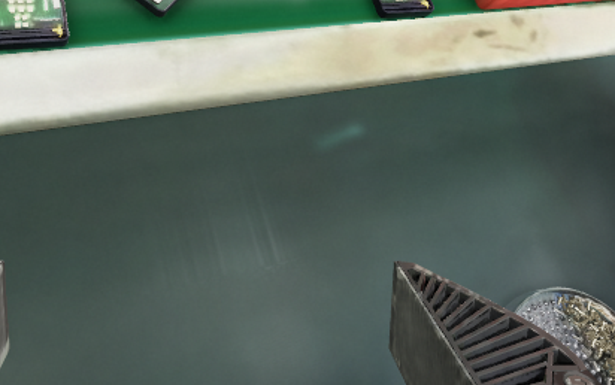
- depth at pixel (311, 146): 390 mm
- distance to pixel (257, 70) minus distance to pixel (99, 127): 59 mm
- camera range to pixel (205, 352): 325 mm
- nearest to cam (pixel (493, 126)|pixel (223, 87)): pixel (223, 87)
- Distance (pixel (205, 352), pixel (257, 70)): 177 mm
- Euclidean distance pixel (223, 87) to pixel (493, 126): 208 mm
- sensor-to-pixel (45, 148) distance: 313 mm
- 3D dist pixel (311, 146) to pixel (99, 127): 137 mm
